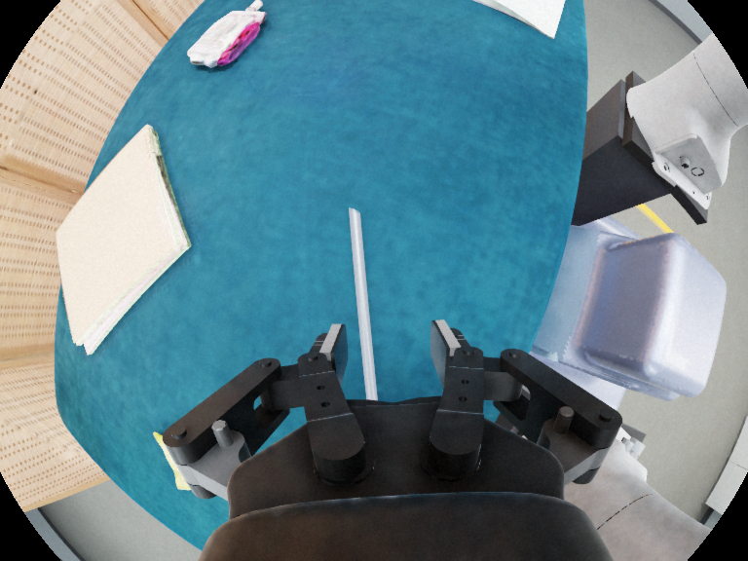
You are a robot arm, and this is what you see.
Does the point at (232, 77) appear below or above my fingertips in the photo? Above.
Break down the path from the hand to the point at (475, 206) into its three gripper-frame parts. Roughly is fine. 9 cm right; 8 cm up; 14 cm forward.
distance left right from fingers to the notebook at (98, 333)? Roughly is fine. 42 cm left.
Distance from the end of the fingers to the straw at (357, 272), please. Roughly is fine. 12 cm.
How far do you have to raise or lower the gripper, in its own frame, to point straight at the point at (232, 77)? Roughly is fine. 27 cm up.
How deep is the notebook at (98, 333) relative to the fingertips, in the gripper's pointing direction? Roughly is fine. 11 cm.
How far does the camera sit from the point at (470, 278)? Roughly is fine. 27 cm.
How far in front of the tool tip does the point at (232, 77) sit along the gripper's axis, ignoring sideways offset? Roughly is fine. 20 cm.
